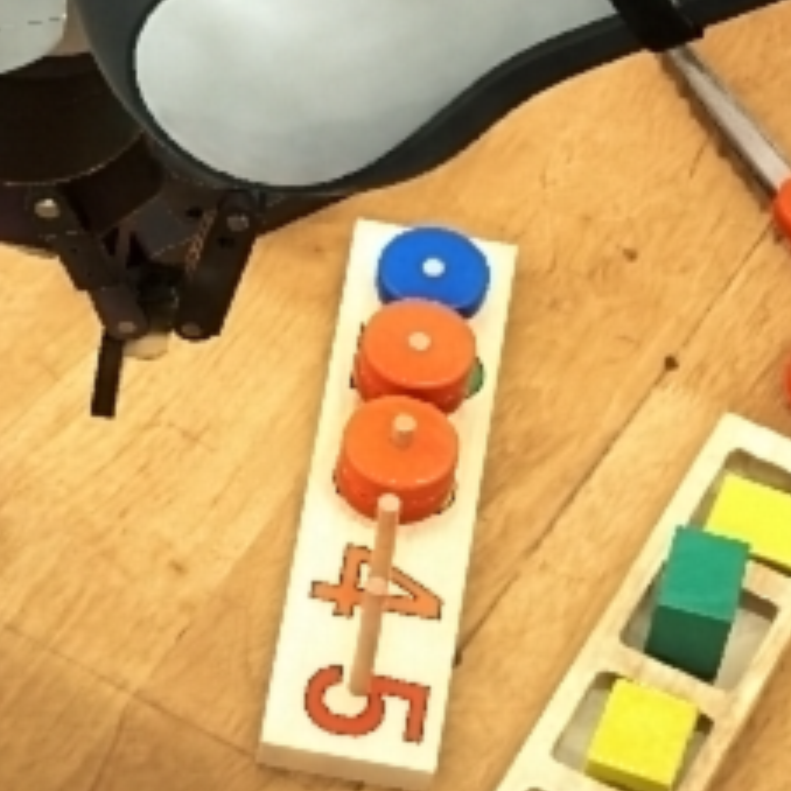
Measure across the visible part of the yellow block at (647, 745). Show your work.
Physical size ≈ 2.6 cm
Edges: (598, 727), (682, 759)
Apparent size = sqrt((682 - 598)^2 + (759 - 727)^2) = 90 px
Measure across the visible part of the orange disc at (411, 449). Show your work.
Physical size ≈ 3.7 cm
Edges: (340, 449), (458, 449)
Apparent size = 458 - 340 = 118 px
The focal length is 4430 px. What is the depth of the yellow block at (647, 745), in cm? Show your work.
Depth = focal length * physical size / apparent size = 4430 * 2.6 / 90 = 128.0 cm
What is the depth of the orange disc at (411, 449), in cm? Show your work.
Depth = focal length * physical size / apparent size = 4430 * 3.7 / 118 = 138.9 cm
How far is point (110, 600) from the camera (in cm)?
137.6
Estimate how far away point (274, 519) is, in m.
1.397
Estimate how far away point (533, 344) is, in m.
1.443
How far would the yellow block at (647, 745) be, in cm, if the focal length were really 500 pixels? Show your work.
Depth = focal length * physical size / apparent size = 500 * 2.6 / 90 = 14.4 cm
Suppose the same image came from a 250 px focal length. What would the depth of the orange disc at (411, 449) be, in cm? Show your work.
Depth = focal length * physical size / apparent size = 250 * 3.7 / 118 = 7.8 cm
